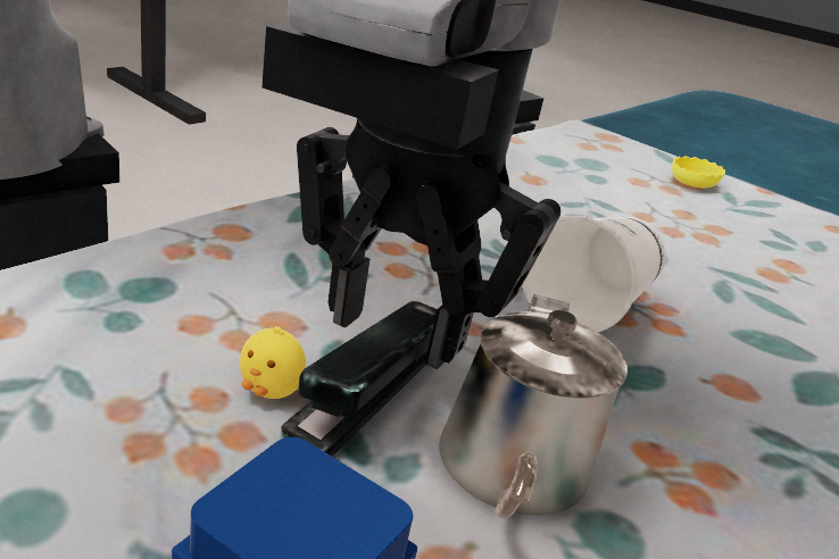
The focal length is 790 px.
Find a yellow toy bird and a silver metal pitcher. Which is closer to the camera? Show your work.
Yellow toy bird: at (266, 350), depth ≈ 40.4 cm
Silver metal pitcher: at (538, 450), depth ≈ 34.5 cm
Depths: 34.5 < 40.4
Closer to the camera: silver metal pitcher
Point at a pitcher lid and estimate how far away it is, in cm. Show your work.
Pixel: (559, 342)
Endpoints: (490, 320), (620, 385)
Size in pixels = sqrt((620 - 490)^2 + (385 - 320)^2) = 145 px
True size ≈ 6.4 cm
Distance from the camera = focal length * true size / size in pixels = 790 * 6.4 / 145 = 34.9 cm
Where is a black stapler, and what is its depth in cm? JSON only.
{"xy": [367, 358], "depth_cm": 39.3}
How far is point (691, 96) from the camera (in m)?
1.06
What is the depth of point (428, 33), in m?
0.27
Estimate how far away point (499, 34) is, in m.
0.31
